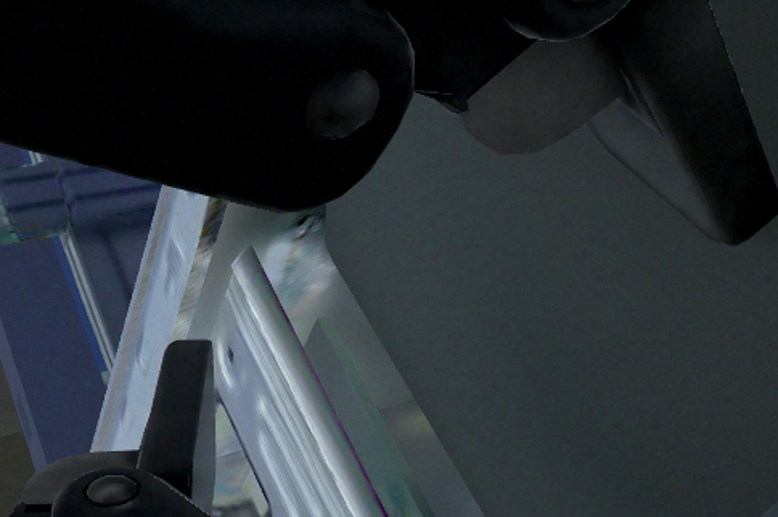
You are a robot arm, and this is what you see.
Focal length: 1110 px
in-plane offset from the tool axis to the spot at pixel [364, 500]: 1.9 centimetres to the left, 4.1 centimetres down
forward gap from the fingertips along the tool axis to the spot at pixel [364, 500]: 2.3 centimetres
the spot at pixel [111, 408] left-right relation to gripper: left
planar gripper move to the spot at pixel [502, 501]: 0.5 centimetres to the right, 3.8 centimetres down
